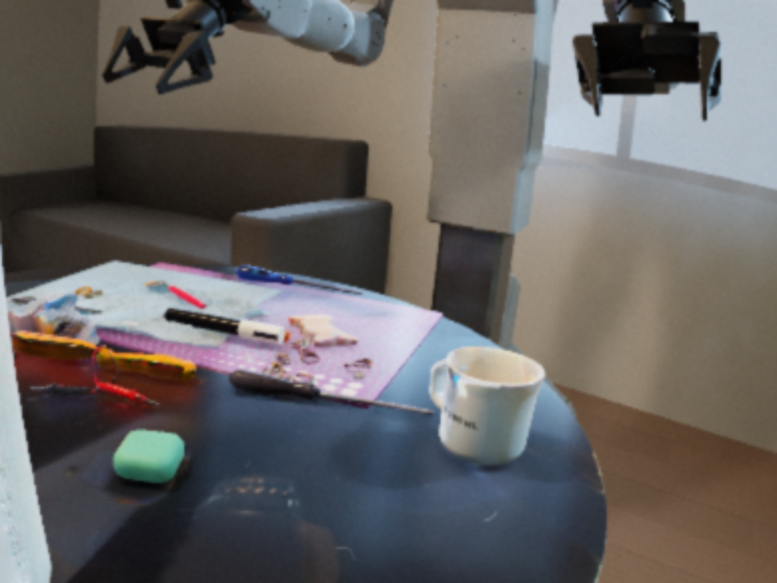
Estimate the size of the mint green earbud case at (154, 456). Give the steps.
Actual size ≈ 4.7 cm
Endpoints: (116, 452), (181, 460)
Size in pixels = sqrt((181 - 116)^2 + (460 - 452)^2) = 65 px
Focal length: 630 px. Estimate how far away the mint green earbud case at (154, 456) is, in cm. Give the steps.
Distance = focal length * actual size / size in pixels = 630 * 4.7 / 65 = 45.6 cm
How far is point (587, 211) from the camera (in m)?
2.20
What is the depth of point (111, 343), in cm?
65.7
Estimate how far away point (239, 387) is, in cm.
56.1
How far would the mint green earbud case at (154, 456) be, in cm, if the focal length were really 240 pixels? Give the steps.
Distance = focal length * actual size / size in pixels = 240 * 4.7 / 65 = 17.4 cm
